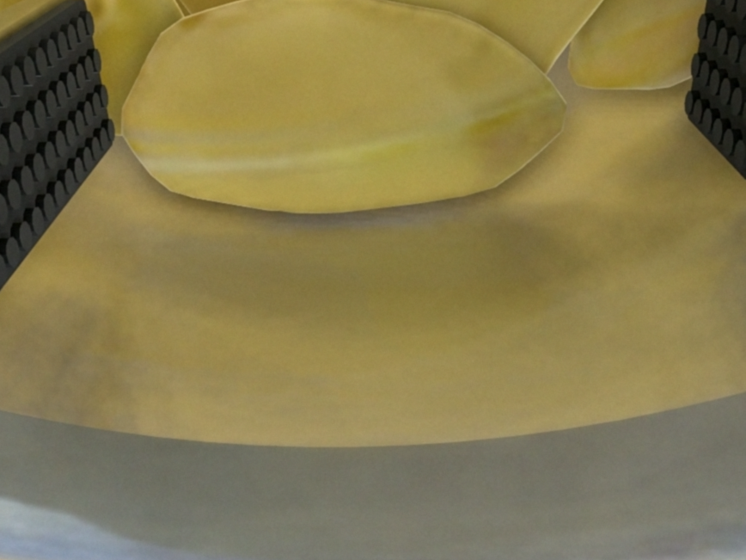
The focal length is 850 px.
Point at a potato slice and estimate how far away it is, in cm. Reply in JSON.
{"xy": [275, 69], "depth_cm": 13.0}
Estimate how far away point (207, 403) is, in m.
0.121
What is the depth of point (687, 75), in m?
0.136
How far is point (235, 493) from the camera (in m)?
0.111
